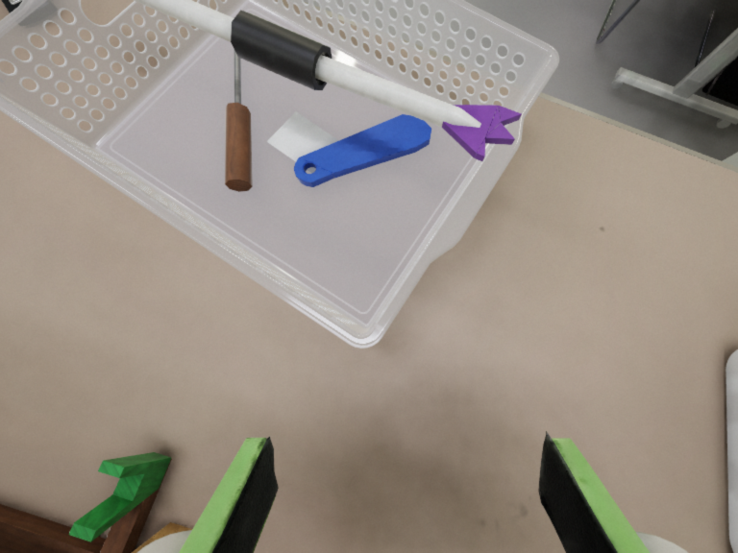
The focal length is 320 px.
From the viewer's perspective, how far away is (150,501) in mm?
204

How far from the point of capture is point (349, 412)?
213 millimetres

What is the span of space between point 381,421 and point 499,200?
18.6cm

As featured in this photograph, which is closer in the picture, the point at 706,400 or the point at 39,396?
the point at 706,400

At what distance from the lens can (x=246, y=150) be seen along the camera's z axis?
0.247 meters

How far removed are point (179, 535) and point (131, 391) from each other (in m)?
0.187

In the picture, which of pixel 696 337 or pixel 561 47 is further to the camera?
pixel 561 47

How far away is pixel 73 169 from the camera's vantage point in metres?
0.270

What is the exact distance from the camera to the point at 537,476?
0.195 m

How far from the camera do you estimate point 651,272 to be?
0.221 metres

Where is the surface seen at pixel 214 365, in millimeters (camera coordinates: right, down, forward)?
(-102, 61, 227)

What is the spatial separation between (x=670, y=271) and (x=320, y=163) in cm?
27.9

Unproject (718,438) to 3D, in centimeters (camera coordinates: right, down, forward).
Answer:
(23.7, 10.9, 19.2)

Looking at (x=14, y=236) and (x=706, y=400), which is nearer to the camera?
(x=706, y=400)

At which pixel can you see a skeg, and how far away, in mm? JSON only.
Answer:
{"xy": [395, 141], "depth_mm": 248}

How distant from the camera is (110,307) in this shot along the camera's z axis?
9.49 inches

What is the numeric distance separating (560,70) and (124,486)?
181.2 cm

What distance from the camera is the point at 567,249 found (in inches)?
9.02
